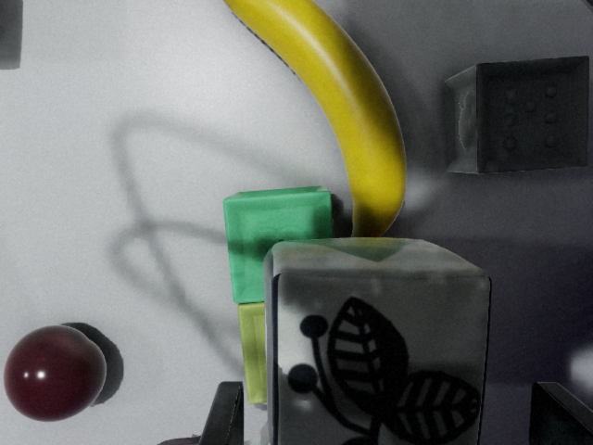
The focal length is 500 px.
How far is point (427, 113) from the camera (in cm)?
29.6
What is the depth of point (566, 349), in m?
0.315
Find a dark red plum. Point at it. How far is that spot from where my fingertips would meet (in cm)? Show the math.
Where the fingertips would meet: at (378, 391), depth: about 16.0 cm
Dark red plum: at (41, 362), depth: about 26.7 cm
Forward = object depth - fingertip depth = 26.7 - 16.0 = 10.7 cm
Right of the fingertips: about -16.3 cm
Down from the fingertips: about 2.1 cm
Total distance = sqrt(forward^2 + right^2 + down^2) = sqrt(10.7^2 + (-16.3)^2 + 2.1^2) = 19.6 cm
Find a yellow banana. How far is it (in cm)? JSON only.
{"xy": [358, 122], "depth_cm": 26.2}
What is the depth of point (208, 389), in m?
0.318
